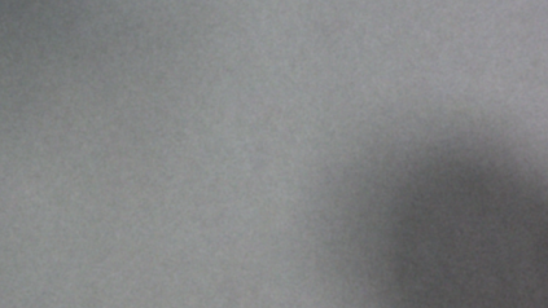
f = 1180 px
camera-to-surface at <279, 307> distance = 24.1 cm
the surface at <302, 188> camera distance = 24.4 cm
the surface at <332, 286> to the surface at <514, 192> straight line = 4.2 cm
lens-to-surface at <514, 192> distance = 24.1 cm
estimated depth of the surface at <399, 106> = 24.5 cm
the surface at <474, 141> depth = 24.3 cm
